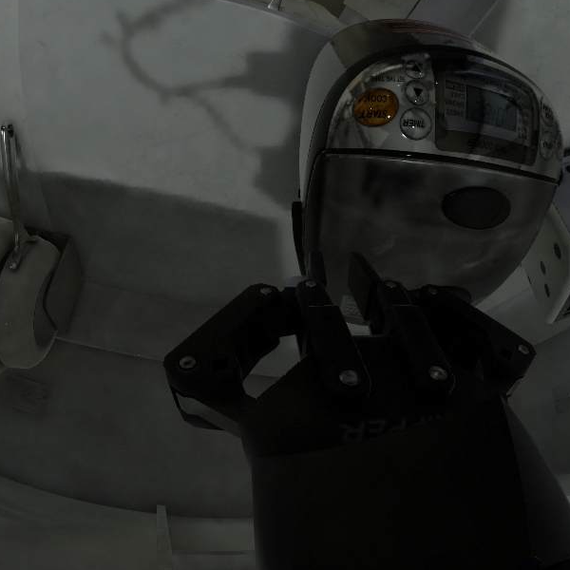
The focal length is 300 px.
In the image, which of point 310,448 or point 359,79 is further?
point 359,79

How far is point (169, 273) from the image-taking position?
608 millimetres

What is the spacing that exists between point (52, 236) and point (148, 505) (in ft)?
1.944

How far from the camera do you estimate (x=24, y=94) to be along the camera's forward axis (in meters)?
0.230

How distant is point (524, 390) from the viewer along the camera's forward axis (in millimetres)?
612

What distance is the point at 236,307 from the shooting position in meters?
0.110

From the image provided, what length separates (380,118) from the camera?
14.9 centimetres

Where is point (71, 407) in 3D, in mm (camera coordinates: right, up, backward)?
(-465, -265, -508)

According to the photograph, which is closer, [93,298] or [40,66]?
[40,66]

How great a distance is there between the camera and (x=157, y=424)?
57.5 centimetres

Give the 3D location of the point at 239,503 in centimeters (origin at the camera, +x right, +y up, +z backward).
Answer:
(-9.9, -49.0, -55.3)

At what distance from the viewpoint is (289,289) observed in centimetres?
13.3

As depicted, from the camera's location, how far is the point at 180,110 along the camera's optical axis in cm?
30.2

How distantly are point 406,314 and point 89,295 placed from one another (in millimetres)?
731

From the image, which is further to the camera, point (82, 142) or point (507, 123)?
point (82, 142)

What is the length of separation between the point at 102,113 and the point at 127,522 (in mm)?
650

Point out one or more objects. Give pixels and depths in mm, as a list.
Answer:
- pan rack (58,304): 484 mm

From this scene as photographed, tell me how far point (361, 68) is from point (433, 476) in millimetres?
195
